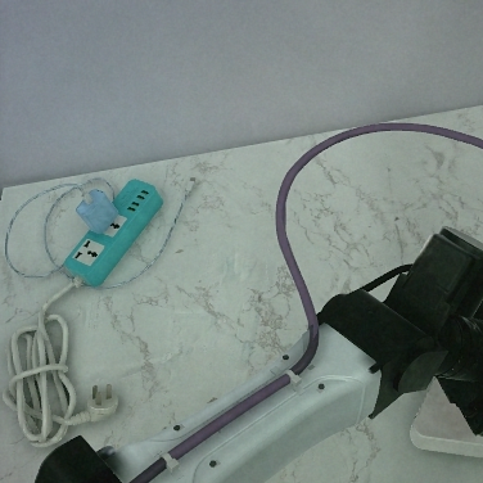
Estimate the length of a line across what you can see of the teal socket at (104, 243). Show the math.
Physical span ≈ 17.2 cm
Opposite edges: (73, 283), (152, 185)
Span in the image = √((152 − 73)² + (283 − 185)²) = 126 px
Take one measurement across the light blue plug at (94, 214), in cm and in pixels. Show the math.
Physical span ≈ 4.2 cm
Opposite edges: (86, 223), (109, 200)
Span in the image = √((109 − 86)² + (223 − 200)²) = 33 px
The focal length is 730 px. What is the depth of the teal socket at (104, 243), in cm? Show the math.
Distance from the camera = focal length × physical span ÷ span in the image = 730 × 17.2 ÷ 126 = 99.7 cm
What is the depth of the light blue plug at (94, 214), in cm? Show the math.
Distance from the camera = focal length × physical span ÷ span in the image = 730 × 4.2 ÷ 33 = 92.9 cm
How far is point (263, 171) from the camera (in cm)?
104.5
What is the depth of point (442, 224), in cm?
93.8
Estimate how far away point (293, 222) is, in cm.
98.4
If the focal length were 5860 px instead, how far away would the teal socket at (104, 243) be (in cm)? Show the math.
Distance from the camera = focal length × physical span ÷ span in the image = 5860 × 17.2 ÷ 126 = 799.9 cm
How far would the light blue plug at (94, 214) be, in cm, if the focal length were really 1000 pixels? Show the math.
Distance from the camera = focal length × physical span ÷ span in the image = 1000 × 4.2 ÷ 33 = 127.3 cm
